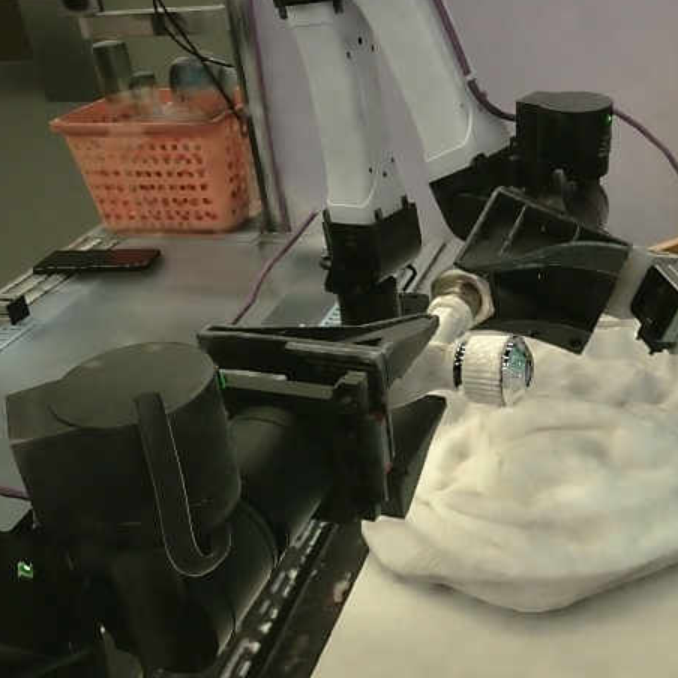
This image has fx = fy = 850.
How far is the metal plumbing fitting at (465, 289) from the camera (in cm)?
52.8
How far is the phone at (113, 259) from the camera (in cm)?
118.3
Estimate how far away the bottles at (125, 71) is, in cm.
113.3
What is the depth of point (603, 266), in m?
0.57
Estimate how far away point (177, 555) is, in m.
0.28
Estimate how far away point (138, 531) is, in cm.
29.3
